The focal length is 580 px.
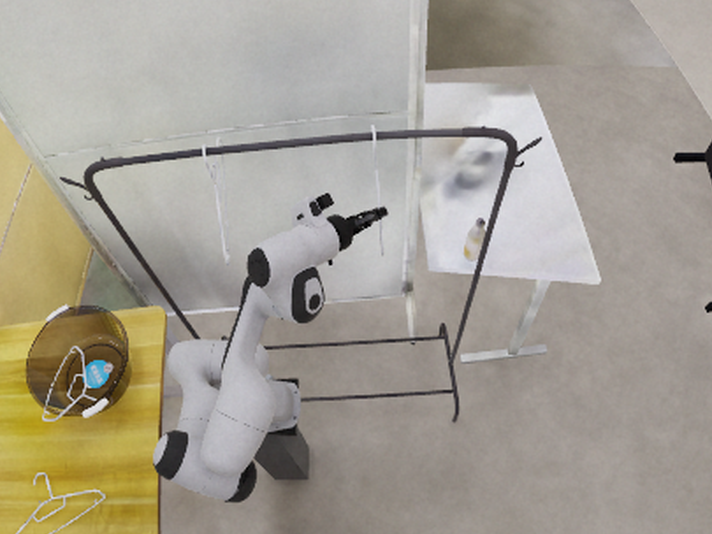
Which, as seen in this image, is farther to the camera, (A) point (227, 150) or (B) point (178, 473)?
(A) point (227, 150)

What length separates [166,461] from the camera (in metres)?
1.014

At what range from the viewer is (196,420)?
118.4 cm

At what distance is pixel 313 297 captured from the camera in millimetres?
1077

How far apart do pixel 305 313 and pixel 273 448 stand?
2.961ft

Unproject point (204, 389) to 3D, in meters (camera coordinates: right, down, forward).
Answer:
(-0.340, 0.271, 1.245)

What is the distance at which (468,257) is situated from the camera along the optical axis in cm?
177.2

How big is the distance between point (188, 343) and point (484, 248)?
2.719 ft

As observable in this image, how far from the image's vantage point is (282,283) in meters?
1.039

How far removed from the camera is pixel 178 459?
3.345 feet

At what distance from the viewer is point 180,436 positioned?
1.051 m

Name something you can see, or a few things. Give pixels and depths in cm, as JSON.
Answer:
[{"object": "dark clothes rack", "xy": [498, 132], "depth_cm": 120.4}]

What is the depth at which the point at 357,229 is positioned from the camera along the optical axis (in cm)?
118.7

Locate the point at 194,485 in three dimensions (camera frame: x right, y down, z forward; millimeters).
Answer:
(-317, 422, 1038)

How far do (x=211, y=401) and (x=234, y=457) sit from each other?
10.36 inches

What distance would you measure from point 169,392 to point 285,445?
83.5cm

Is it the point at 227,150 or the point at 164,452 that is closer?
the point at 164,452
